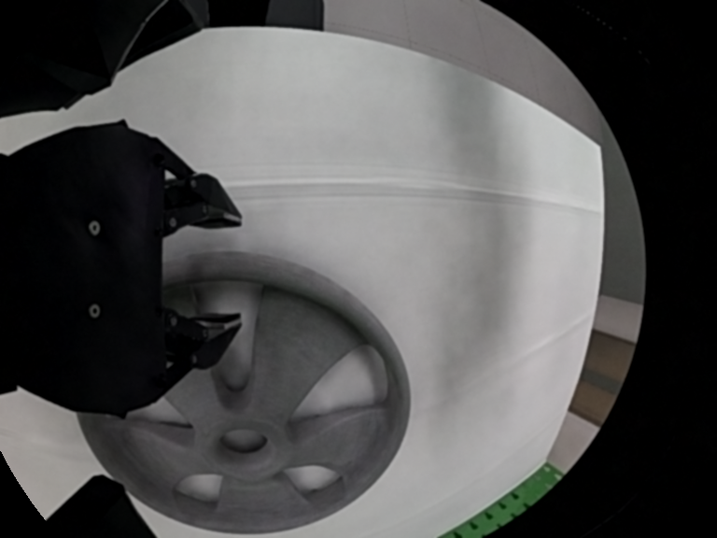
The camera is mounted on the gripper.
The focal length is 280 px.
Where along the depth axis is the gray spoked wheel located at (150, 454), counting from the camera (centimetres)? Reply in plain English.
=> The camera sees the gray spoked wheel located at (150, 454) at a depth of 15.9 centimetres.
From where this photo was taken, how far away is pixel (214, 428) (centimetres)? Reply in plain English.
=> The distance from the camera to pixel (214, 428) comes out to 15.3 centimetres.
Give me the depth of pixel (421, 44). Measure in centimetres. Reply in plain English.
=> From the viewpoint of this photo, pixel (421, 44) is 109.7 centimetres away.
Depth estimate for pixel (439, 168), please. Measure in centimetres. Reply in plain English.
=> From the viewpoint of this photo, pixel (439, 168) is 24.4 centimetres away.
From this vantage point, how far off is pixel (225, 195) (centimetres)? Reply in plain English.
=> The distance from the camera to pixel (225, 195) is 12.8 centimetres.
